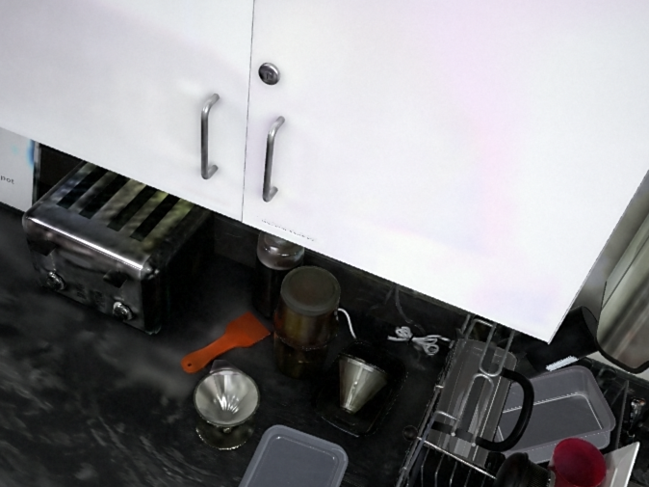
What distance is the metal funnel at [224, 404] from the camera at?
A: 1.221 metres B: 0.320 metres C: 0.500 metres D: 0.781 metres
A
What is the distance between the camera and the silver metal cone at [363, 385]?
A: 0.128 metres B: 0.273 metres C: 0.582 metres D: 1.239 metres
D
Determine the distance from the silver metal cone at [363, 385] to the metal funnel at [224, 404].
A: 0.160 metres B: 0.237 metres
B
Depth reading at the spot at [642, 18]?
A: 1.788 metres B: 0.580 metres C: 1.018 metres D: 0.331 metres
B
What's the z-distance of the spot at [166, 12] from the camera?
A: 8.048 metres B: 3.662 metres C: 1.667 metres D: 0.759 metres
D
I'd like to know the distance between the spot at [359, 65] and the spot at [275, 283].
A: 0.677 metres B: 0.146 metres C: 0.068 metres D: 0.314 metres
A
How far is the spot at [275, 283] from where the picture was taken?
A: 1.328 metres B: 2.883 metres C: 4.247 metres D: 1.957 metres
A
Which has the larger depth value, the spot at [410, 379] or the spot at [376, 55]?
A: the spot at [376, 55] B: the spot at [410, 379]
B
